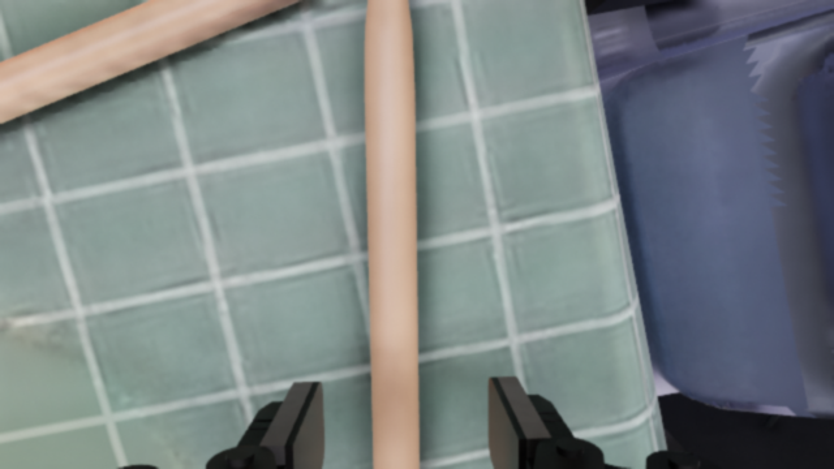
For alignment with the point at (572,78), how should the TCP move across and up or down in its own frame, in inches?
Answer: 2in right, 4in up
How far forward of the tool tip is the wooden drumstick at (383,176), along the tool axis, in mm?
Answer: around 39mm
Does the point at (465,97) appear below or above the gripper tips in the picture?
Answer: above
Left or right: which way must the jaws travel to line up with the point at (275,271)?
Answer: left
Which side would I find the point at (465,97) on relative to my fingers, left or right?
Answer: right
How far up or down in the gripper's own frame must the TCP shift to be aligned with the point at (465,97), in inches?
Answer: 3in up
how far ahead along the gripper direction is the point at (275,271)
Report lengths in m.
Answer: around 0.06m
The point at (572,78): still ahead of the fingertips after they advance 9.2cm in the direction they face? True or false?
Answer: false
